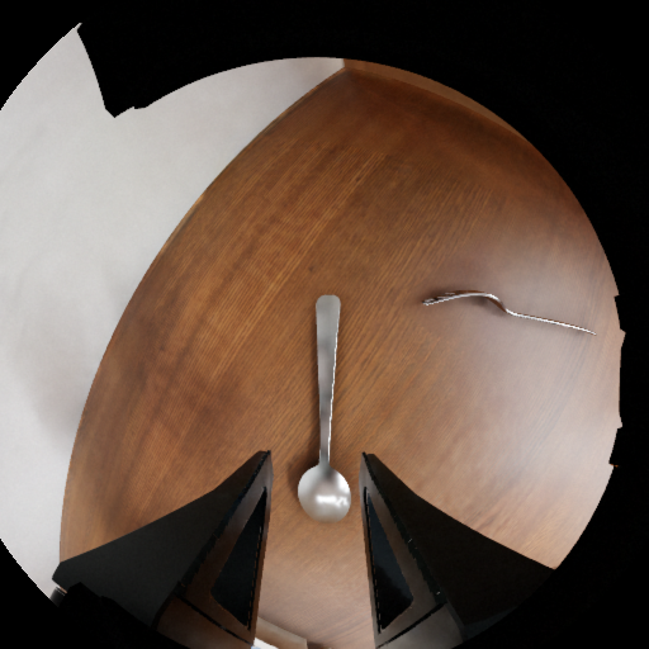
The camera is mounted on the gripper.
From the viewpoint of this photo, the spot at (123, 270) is 210 millimeters away.
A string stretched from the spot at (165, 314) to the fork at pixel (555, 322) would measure 352 millimeters.
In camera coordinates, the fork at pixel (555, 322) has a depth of 165 millimeters.
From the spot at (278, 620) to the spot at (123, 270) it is 414 millimeters.
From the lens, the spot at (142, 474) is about 207 millimeters away.
